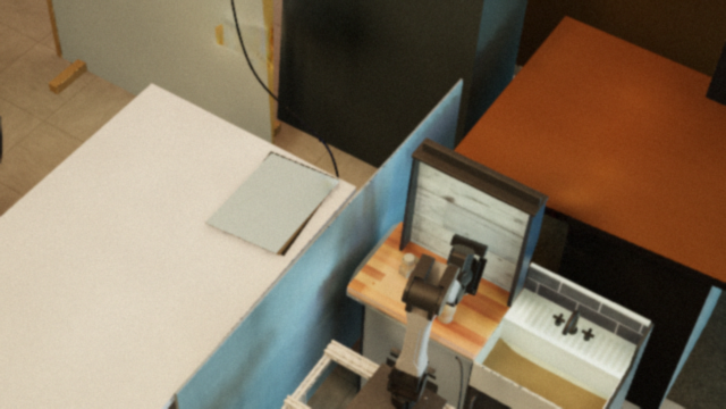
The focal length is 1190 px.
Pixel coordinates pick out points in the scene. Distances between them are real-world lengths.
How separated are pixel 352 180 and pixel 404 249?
924 millimetres

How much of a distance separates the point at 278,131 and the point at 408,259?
125.3 cm

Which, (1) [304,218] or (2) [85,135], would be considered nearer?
(1) [304,218]

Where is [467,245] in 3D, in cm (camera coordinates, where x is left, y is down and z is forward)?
(-26.3, 10.4, 299.0)

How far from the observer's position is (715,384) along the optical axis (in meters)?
3.673

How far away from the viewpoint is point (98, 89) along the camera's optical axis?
4404 millimetres

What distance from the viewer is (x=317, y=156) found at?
423.2 cm

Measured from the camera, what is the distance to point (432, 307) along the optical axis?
2.628 meters

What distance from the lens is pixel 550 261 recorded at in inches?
155.97

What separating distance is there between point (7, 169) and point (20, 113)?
0.278 meters

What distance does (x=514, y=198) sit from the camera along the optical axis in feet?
9.609

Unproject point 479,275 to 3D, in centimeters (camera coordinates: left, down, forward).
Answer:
(-29.8, 18.2, 305.7)

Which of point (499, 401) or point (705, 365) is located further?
point (705, 365)

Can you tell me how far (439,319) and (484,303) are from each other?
0.451ft

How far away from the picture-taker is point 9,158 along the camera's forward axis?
415.9cm

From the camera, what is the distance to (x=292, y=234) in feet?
10.049

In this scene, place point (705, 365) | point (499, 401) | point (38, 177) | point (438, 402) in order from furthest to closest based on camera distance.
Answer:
point (38, 177) → point (705, 365) → point (499, 401) → point (438, 402)
